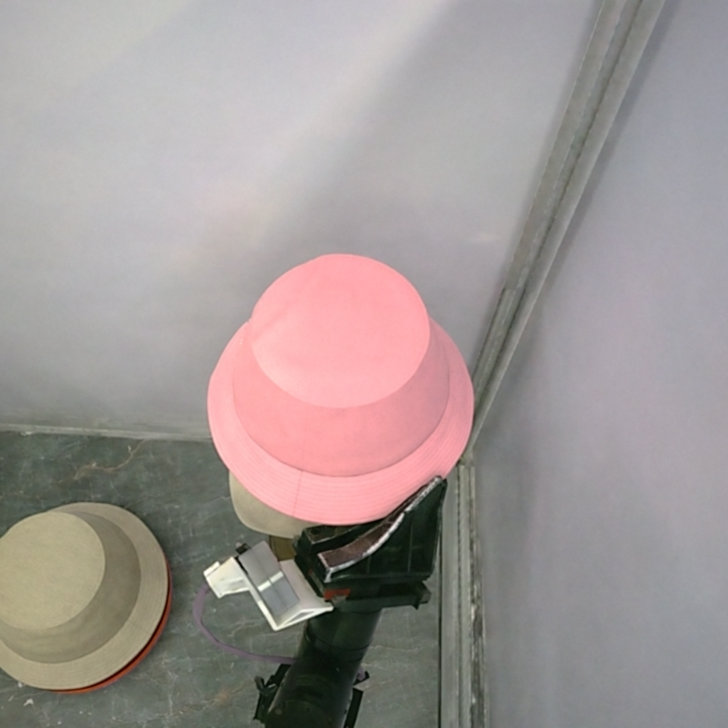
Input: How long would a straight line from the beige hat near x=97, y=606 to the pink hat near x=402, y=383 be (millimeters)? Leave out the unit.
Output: 527
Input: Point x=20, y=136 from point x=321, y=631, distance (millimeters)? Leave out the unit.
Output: 488
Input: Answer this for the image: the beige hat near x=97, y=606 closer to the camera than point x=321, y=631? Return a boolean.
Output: False
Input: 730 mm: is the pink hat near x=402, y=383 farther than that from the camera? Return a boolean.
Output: False
